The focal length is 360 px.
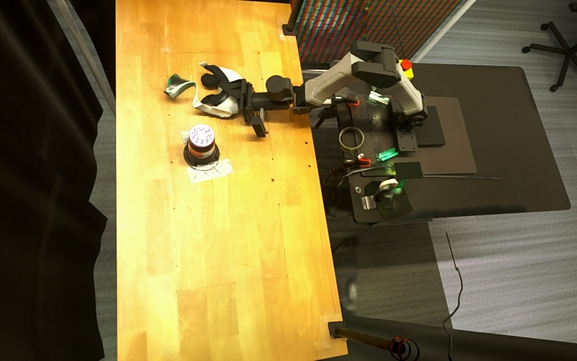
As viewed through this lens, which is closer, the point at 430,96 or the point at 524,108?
the point at 430,96

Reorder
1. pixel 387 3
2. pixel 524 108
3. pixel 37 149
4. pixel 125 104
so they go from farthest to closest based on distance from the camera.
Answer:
pixel 387 3 > pixel 524 108 > pixel 37 149 > pixel 125 104

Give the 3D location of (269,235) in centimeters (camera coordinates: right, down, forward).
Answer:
(-5.5, 16.1, 106.2)

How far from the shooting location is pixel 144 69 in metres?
1.130

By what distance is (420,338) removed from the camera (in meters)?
1.121

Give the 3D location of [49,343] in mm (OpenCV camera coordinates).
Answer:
(-722, 493, 1095)

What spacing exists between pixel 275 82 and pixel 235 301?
2.007 ft

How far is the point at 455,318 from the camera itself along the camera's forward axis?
2041mm

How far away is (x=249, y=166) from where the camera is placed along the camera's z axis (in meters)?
1.113

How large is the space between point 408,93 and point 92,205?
51.42 inches

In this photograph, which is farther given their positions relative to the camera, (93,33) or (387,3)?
(387,3)

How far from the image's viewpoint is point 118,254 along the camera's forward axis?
95.3 cm

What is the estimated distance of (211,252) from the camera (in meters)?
1.009

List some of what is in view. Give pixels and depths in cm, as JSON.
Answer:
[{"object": "white headset", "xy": [218, 108], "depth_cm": 108.4}]

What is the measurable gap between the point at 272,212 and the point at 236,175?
15.6cm

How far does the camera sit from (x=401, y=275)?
2.043 meters

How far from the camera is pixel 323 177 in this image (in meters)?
2.117

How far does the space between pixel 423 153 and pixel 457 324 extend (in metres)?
1.264
